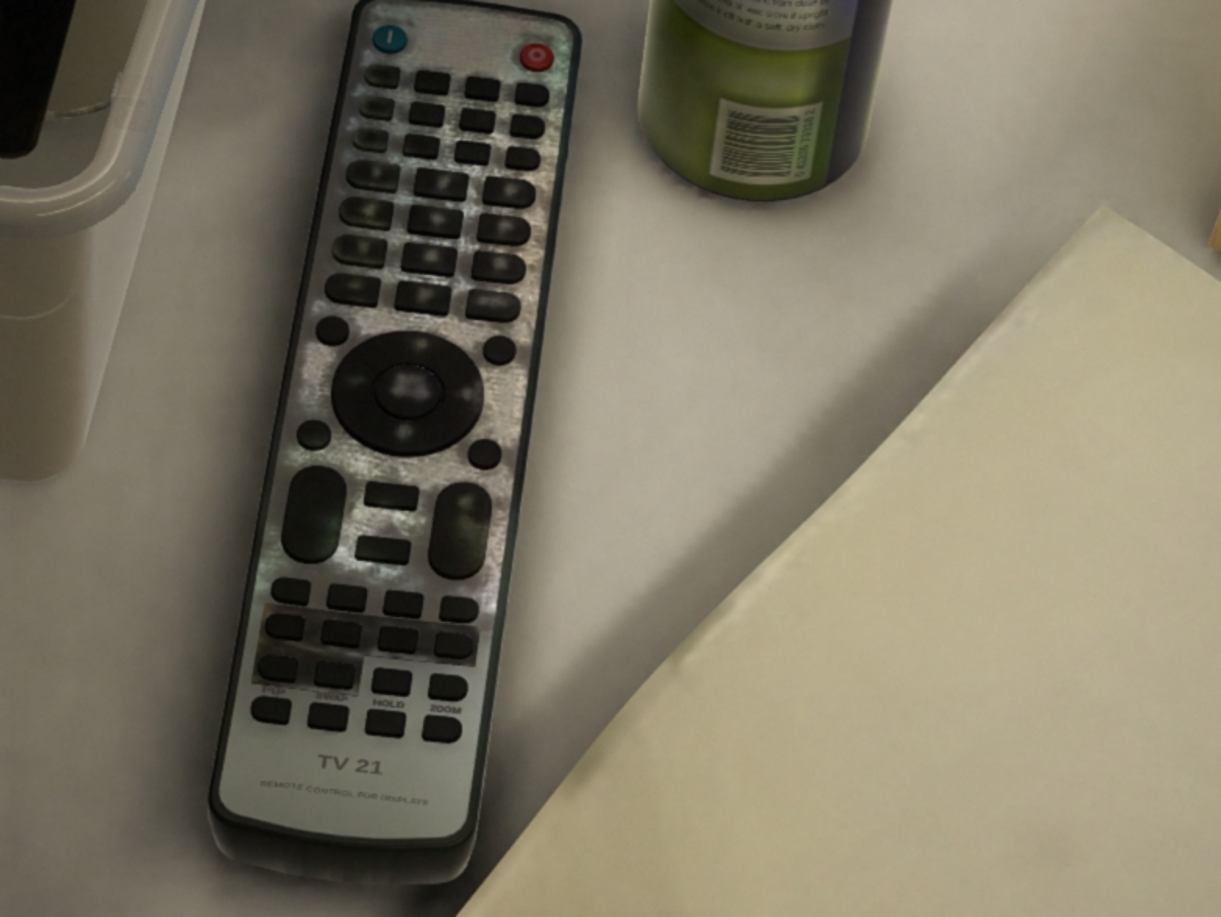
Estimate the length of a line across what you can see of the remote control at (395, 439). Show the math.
True size ≈ 5.0 cm
Opposite edges: (273, 422), (527, 458)
Size in the image = √((527 − 273)² + (458 − 422)²) = 257 px
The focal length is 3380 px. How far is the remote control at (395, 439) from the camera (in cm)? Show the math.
Depth = focal length × true size ÷ size in the image = 3380 × 5.0 ÷ 257 = 65.8 cm
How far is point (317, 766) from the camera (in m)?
0.613
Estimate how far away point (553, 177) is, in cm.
69.8
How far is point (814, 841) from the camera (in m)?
0.594
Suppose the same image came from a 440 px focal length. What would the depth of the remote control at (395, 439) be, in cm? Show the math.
Depth = focal length × true size ÷ size in the image = 440 × 5.0 ÷ 257 = 8.6 cm
